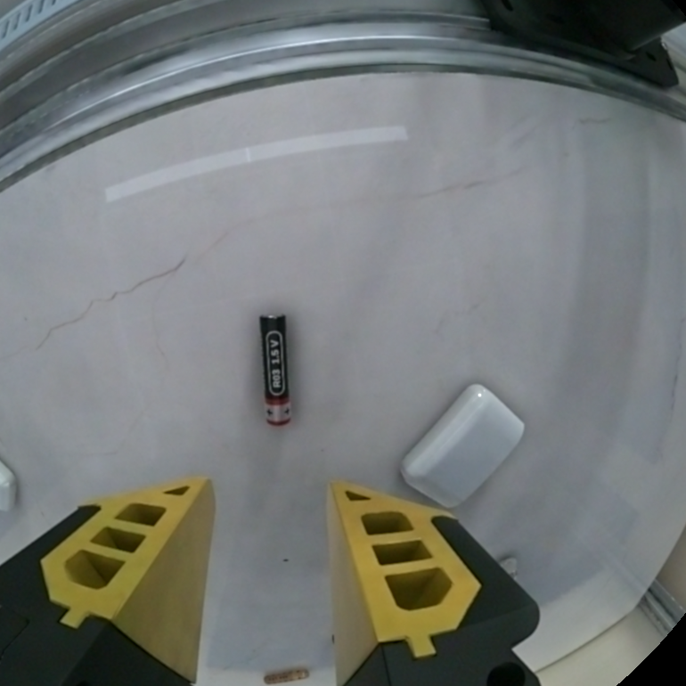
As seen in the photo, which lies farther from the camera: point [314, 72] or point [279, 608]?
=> Point [279, 608]
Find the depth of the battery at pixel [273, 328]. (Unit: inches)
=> 4.7 in
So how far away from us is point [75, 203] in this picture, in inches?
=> 4.1 in
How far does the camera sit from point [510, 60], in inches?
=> 4.6 in
